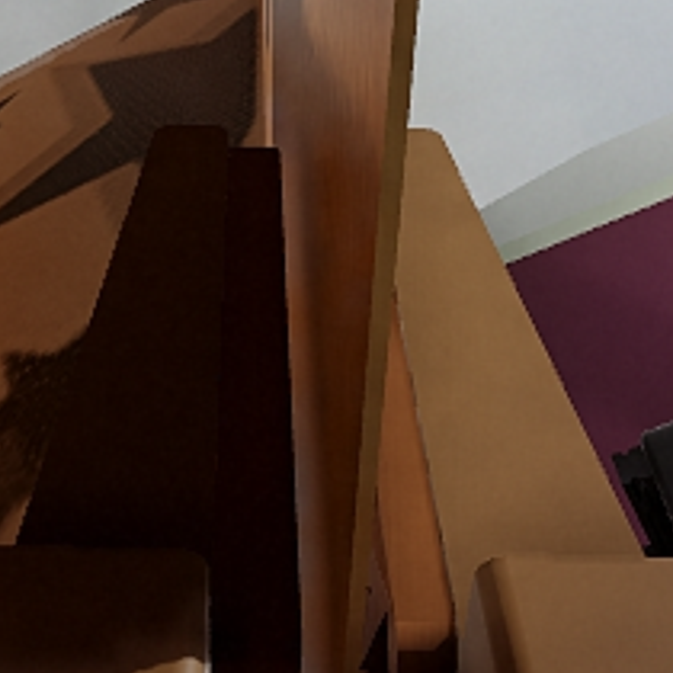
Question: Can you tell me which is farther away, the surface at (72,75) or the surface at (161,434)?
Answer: surface at (72,75)

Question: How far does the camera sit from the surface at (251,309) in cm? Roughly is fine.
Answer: 5

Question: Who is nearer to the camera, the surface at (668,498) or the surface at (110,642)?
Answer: surface at (110,642)

